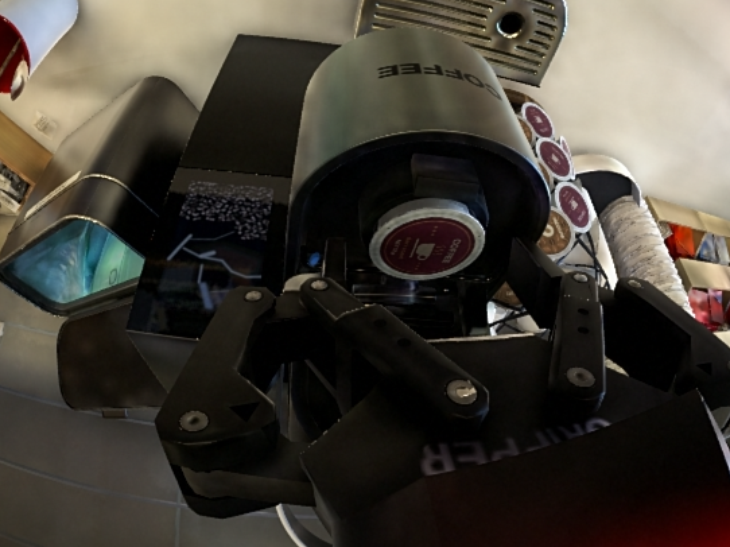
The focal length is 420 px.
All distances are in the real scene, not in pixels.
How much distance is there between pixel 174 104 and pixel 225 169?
21.8 cm

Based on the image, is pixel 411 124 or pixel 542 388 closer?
pixel 542 388

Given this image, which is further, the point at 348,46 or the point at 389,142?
the point at 348,46

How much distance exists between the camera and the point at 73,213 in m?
0.289

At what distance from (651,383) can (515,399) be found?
0.207ft

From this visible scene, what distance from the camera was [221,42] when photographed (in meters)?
0.380

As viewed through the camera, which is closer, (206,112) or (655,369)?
(655,369)

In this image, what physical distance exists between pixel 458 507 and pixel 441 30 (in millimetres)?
394

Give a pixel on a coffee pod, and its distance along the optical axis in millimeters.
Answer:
(404, 245), 179 millimeters

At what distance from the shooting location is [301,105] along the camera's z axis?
0.319 meters

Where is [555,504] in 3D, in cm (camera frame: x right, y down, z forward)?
(2.0, 2.5, 3.8)

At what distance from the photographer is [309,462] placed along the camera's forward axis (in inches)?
2.78

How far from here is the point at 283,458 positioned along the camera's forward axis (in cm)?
7.6

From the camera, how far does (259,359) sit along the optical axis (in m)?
0.116

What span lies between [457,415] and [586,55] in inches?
19.11

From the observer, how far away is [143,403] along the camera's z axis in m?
0.365

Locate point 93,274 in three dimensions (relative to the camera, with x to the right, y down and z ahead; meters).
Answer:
(-0.330, 0.008, 0.445)

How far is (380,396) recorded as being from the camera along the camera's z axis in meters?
0.086
